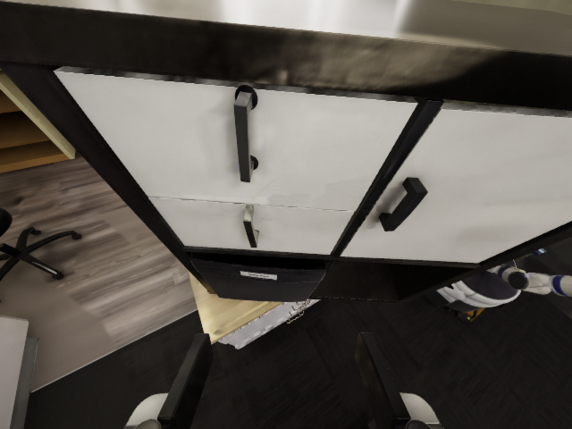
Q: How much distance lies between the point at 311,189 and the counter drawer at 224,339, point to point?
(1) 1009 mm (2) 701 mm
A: (2) 701 mm
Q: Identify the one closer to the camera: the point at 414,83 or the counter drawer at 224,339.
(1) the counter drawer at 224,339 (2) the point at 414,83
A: (2) the point at 414,83
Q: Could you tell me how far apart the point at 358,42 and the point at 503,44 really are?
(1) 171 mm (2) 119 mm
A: (2) 119 mm
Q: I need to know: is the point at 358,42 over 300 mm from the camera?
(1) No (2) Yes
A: (1) No
